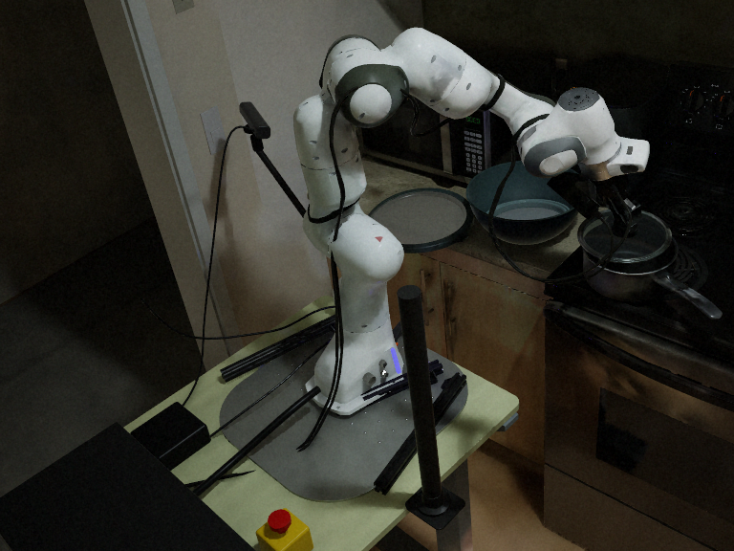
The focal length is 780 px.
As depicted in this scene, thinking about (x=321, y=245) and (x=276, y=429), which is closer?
(x=321, y=245)

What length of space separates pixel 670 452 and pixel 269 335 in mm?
969

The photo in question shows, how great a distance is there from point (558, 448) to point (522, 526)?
38.9 centimetres

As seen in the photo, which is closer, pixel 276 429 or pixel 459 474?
pixel 276 429

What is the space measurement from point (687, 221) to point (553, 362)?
46.1 centimetres

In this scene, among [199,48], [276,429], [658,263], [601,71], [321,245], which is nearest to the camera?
[321,245]

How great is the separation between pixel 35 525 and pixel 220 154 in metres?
1.040

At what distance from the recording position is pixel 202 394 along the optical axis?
1726 millimetres

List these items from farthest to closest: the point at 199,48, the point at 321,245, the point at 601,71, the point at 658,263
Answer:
1. the point at 601,71
2. the point at 199,48
3. the point at 658,263
4. the point at 321,245

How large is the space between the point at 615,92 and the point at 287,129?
888mm

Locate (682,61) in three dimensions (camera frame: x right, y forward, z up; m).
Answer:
(0.787, 1.934, 0.532)

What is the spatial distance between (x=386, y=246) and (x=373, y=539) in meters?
0.520

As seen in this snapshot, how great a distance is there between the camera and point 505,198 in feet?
6.821

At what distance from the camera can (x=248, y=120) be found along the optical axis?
1.762m

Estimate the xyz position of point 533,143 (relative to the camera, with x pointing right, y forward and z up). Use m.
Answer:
(0.307, 1.430, 0.242)

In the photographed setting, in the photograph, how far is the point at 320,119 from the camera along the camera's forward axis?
4.293ft

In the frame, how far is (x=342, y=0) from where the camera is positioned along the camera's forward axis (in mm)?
2206

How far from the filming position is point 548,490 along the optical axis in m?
2.176

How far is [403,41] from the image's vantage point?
1.282 m

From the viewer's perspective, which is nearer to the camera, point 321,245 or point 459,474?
point 321,245

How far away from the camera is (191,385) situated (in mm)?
1754

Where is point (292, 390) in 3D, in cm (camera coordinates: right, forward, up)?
(-16.2, 169.3, -25.1)

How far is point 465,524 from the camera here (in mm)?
1860
